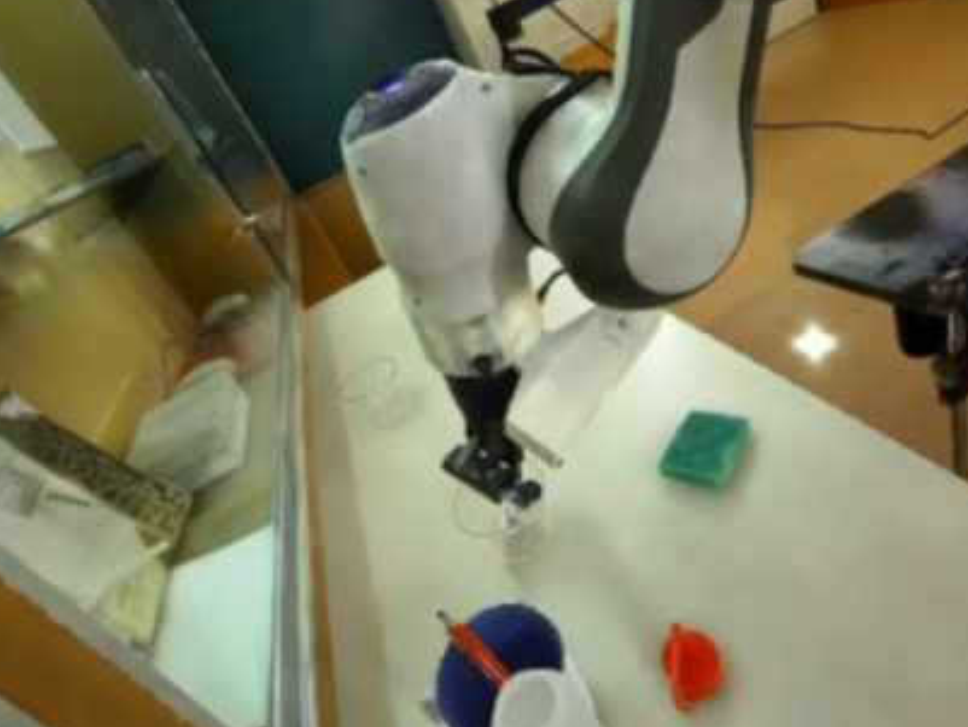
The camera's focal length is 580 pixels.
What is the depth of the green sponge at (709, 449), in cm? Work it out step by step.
Actual span ≈ 6.1 cm
Opposite edges: (676, 433), (735, 462)
Span in the image = sqrt((735 - 676)^2 + (462 - 433)^2) = 66 px
Distance = focal length * actual span / span in the image = 580 * 6.1 / 66 = 53.6 cm
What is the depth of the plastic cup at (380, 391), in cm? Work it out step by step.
Actual span ≈ 7.3 cm
Opposite edges: (362, 410), (398, 374)
Span in the image = sqrt((398 - 362)^2 + (410 - 374)^2) = 51 px
Distance = focal length * actual span / span in the image = 580 * 7.3 / 51 = 83.0 cm
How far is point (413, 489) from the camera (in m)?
0.734
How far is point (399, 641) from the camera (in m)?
0.558
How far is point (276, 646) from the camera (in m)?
0.440
